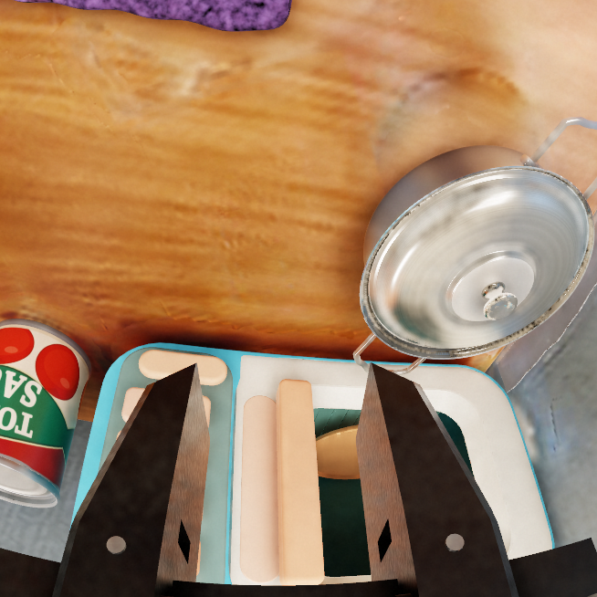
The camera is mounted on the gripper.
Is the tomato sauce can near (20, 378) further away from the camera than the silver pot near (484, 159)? Yes
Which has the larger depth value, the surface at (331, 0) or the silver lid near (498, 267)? The silver lid near (498, 267)
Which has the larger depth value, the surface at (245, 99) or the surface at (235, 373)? The surface at (235, 373)
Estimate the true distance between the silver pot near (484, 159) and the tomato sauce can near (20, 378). About 22.8 cm
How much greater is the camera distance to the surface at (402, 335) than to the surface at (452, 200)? About 5.4 cm
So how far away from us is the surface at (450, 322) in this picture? About 18.2 cm
